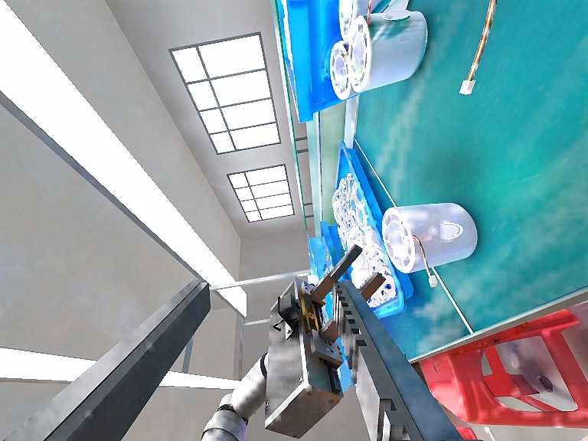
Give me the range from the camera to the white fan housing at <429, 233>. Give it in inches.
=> 6.3 inches
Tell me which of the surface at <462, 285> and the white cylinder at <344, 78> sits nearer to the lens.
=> the surface at <462, 285>
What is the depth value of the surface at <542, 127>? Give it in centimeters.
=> 11.3 centimeters
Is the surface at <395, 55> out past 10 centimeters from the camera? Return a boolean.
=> true
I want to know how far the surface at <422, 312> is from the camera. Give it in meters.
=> 0.271 meters
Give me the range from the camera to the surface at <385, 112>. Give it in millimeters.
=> 276 millimeters
